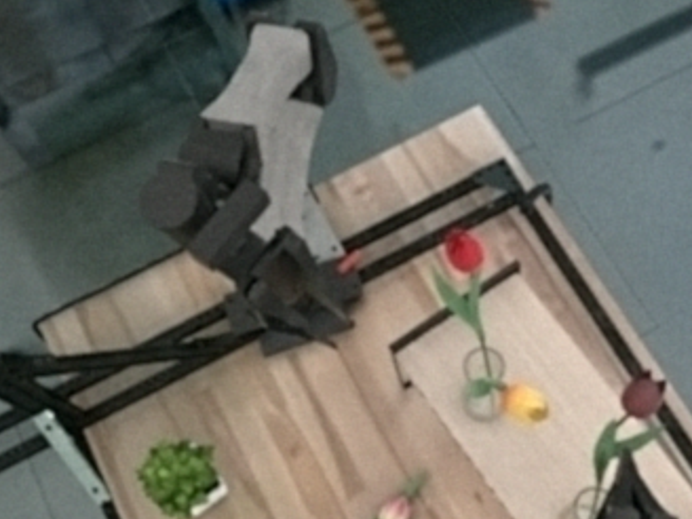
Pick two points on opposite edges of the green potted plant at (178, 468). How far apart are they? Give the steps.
Real size ~ 10.4 cm
Opposite edges: (158, 442), (206, 506)
Size in the image = sqrt((206 - 158)**2 + (506 - 442)**2) = 80 px
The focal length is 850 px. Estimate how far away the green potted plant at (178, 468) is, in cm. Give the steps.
Distance = focal length * real size / size in the image = 850 * 10.4 / 80 = 110.5 cm
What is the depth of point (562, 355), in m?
1.097
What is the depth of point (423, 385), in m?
1.089
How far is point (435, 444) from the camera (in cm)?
121.6
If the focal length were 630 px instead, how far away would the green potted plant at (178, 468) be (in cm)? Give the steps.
Distance = focal length * real size / size in the image = 630 * 10.4 / 80 = 81.9 cm
